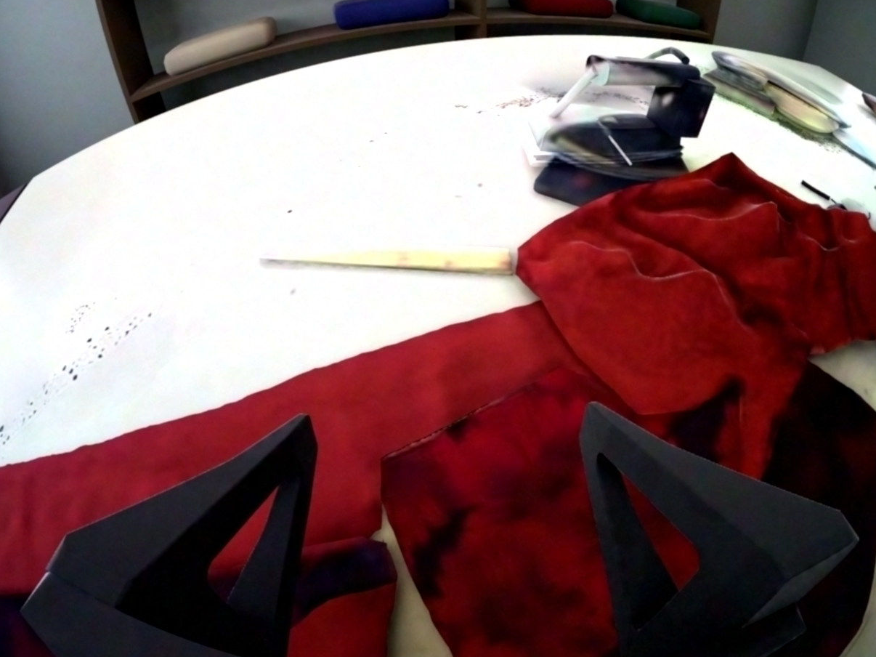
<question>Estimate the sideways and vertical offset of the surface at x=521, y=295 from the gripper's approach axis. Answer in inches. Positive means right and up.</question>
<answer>[2.7, -3.0]</answer>
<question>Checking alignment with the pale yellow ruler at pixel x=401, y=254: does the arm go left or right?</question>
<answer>left</answer>
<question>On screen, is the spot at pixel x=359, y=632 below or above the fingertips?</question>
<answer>below</answer>
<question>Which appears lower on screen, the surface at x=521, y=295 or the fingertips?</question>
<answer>the fingertips</answer>
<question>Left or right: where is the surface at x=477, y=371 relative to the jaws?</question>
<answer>right</answer>
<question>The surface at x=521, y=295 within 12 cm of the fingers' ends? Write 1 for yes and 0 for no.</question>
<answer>0</answer>
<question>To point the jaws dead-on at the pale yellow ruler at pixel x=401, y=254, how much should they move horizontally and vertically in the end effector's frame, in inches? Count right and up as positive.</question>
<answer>[-1.7, -2.1]</answer>
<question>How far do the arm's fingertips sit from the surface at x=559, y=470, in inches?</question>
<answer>7.3</answer>
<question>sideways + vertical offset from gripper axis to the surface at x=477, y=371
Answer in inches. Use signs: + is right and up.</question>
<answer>[0.9, -4.1]</answer>
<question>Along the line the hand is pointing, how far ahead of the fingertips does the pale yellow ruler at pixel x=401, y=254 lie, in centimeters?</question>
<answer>29.6</answer>
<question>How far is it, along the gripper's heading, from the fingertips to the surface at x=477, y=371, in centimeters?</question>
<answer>17.3</answer>
